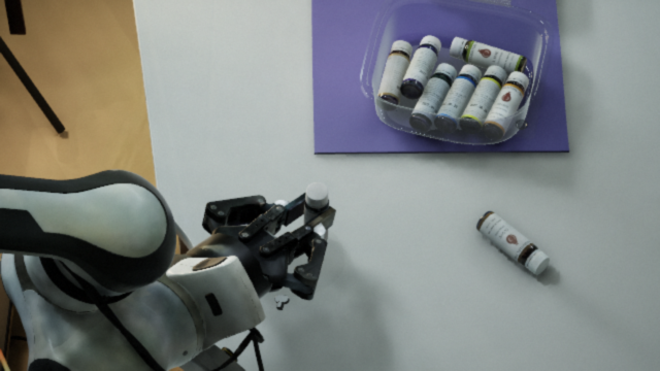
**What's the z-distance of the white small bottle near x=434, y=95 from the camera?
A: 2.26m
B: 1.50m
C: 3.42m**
A: 2.26m

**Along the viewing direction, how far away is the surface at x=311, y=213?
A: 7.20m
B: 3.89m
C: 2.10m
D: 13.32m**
C: 2.10m

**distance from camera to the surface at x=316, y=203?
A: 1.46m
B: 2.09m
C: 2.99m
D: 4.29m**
B: 2.09m

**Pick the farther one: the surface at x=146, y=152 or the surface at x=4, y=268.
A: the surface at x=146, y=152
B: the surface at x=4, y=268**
A: the surface at x=146, y=152

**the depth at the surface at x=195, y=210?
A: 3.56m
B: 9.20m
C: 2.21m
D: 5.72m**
C: 2.21m

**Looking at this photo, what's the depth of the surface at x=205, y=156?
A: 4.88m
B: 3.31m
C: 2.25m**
C: 2.25m

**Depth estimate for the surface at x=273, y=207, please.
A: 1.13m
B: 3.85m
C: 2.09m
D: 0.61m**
C: 2.09m

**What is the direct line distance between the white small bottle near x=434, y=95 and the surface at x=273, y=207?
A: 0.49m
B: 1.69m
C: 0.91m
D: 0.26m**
D: 0.26m

